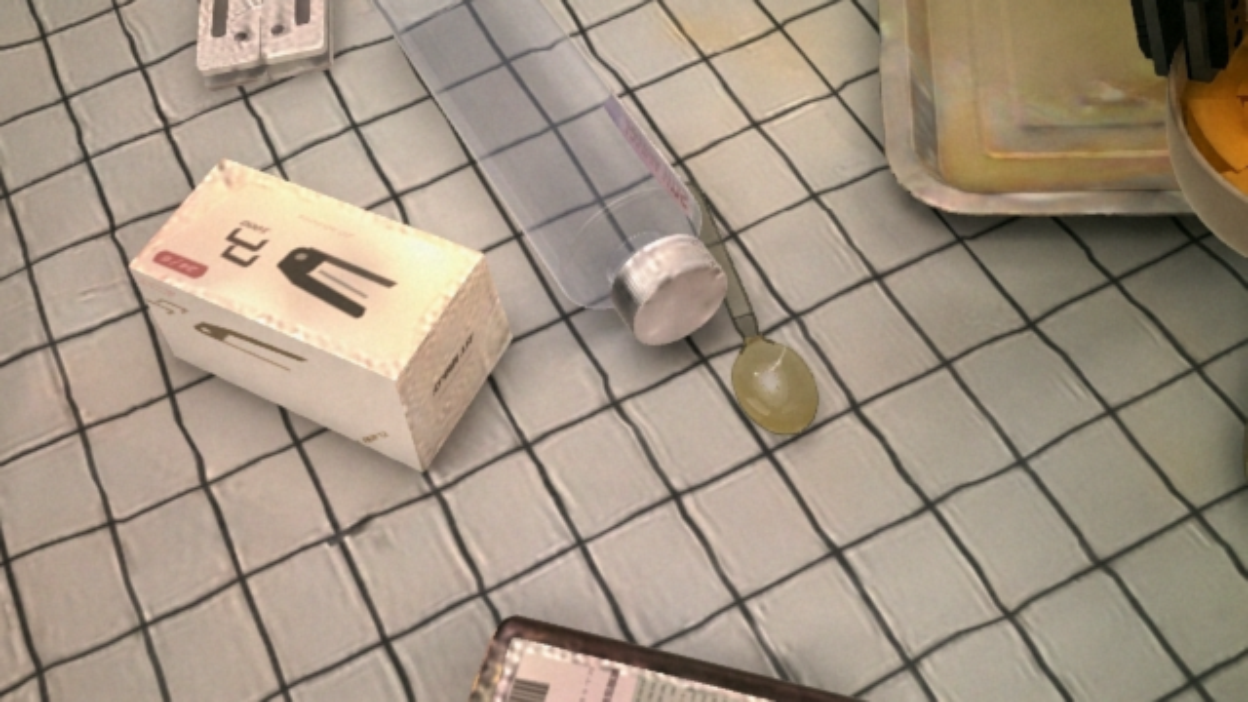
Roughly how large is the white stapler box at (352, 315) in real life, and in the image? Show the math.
Physical size ≈ 13.7 cm
Endpoints: (162, 226), (485, 378)
Apparent size = √((485 - 162)² + (378 - 226)²) = 357 px
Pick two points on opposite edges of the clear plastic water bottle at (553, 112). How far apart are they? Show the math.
Physical size ≈ 6.1 cm
Endpoints: (477, 163), (603, 80)
Apparent size = √((603 - 477)² + (163 - 80)²) = 151 px
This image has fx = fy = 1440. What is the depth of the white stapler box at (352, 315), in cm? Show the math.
Depth = focal length · physical size / apparent size = 1440 · 13.7 / 357 = 55.3 cm
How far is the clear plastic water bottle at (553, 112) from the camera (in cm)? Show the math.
Depth = focal length · physical size / apparent size = 1440 · 6.1 / 151 = 58.2 cm
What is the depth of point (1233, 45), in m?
0.489
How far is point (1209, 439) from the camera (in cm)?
51.4
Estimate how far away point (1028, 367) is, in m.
0.537
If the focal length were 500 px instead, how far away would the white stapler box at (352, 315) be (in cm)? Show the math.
Depth = focal length · physical size / apparent size = 500 · 13.7 / 357 = 19.2 cm
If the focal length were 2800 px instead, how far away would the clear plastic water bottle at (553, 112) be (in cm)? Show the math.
Depth = focal length · physical size / apparent size = 2800 · 6.1 / 151 = 113.1 cm
